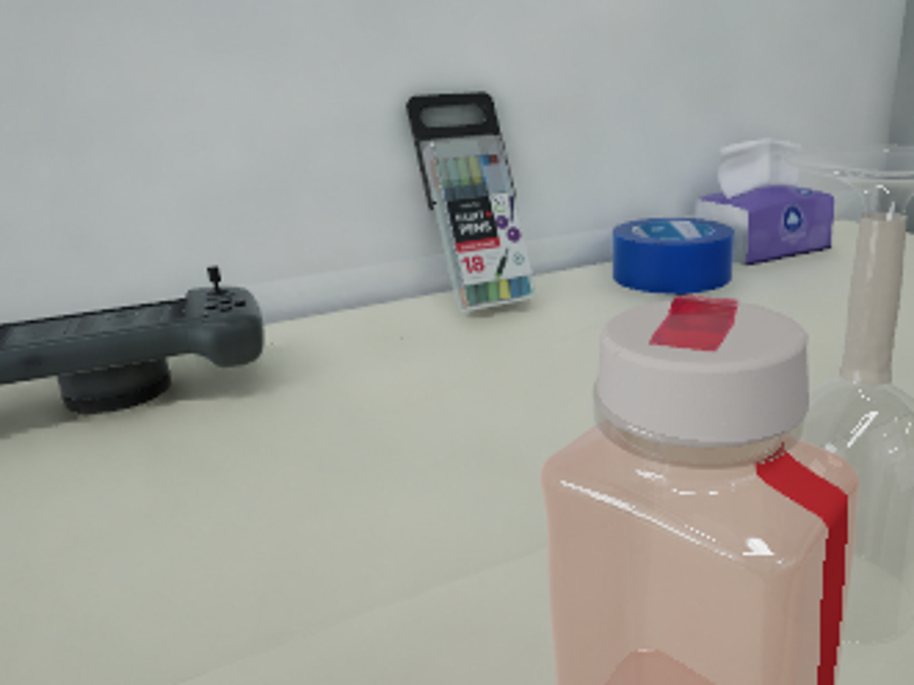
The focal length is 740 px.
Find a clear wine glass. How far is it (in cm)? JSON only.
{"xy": [887, 551], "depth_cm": 25.6}
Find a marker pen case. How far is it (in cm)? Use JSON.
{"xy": [492, 269], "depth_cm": 64.2}
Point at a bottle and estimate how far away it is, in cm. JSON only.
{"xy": [669, 631], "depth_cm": 13.8}
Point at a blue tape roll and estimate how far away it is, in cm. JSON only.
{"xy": [636, 244], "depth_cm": 68.6}
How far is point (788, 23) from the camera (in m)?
0.838
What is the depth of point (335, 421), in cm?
46.7
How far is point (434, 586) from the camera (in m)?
0.317
